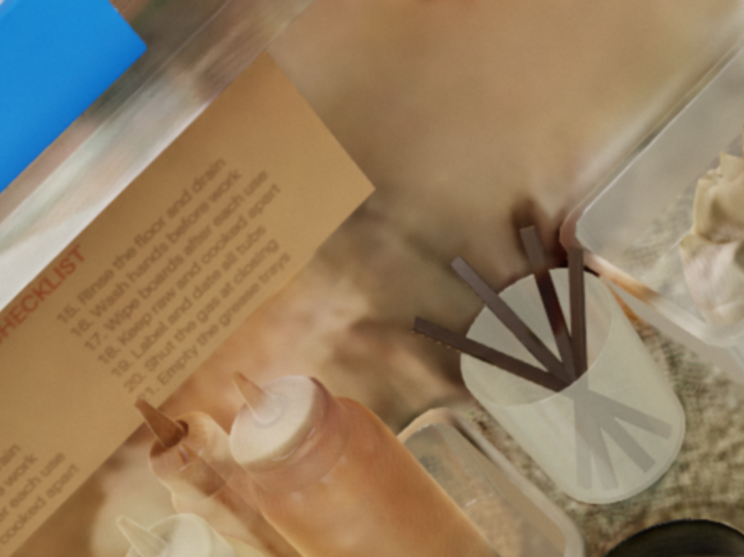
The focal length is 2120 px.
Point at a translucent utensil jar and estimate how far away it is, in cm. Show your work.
Pixel: (614, 427)
Edge pixels: (519, 444), (650, 355)
Span in pixels = sqrt((650 - 519)**2 + (444 - 355)**2) = 158 px
Actual span ~ 8.0 cm
Distance from the camera = focal length * actual span / span in pixels = 2120 * 8.0 / 158 = 107.3 cm
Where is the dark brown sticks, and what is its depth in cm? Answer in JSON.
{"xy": [568, 355], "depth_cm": 108.6}
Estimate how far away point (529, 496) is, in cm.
104.4
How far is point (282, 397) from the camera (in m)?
0.94
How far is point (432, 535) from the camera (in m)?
0.97
